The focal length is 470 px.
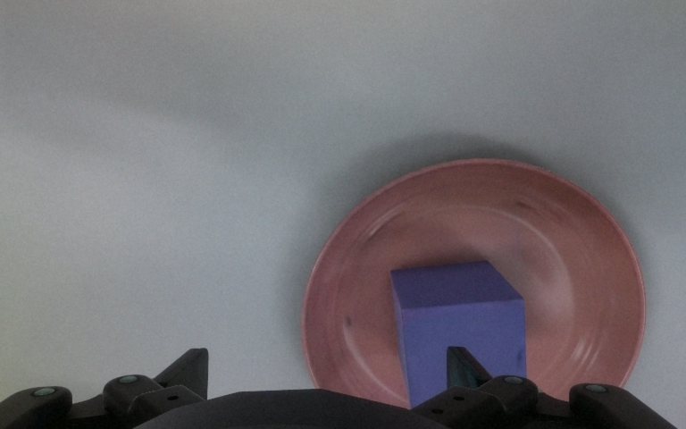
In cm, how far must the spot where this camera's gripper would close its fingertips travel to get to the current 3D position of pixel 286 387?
15.0

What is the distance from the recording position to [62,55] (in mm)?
269

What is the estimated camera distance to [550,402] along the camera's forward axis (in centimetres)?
12.3

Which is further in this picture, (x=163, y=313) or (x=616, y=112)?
(x=163, y=313)

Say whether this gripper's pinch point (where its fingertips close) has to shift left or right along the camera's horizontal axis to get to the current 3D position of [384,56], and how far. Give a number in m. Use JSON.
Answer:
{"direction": "right", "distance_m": 0.029}

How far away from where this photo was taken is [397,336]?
0.984ft

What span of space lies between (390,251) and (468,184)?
61 mm

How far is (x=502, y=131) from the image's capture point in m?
0.275

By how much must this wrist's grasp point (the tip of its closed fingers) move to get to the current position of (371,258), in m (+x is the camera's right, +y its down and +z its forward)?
(0.023, -0.030, 0.108)

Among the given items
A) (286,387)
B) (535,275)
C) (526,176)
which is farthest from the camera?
(286,387)

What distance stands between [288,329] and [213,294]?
0.054 m

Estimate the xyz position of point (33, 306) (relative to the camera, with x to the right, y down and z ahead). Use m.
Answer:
(-0.201, 0.060, 0.305)

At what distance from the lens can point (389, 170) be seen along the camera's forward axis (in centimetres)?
28.1

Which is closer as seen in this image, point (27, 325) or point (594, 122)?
point (594, 122)

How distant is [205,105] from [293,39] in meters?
0.064

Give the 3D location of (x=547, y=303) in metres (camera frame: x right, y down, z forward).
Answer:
(0.127, 0.055, 0.293)

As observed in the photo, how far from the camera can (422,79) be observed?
0.883 ft

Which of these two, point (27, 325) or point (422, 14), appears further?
point (27, 325)

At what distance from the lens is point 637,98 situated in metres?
0.269

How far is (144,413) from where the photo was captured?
9.7 centimetres

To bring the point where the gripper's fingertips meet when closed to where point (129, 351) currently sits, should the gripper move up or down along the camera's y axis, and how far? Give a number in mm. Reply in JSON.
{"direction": "down", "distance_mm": 34}

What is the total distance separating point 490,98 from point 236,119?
14.8 cm

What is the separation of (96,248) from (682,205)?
1.186 ft

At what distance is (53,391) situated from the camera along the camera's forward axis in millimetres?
117

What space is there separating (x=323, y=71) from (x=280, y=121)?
3.8 centimetres

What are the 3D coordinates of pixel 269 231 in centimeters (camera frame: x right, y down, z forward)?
(-4.6, 1.0, 29.1)

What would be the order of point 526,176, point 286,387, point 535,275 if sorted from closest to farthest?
point 526,176
point 535,275
point 286,387
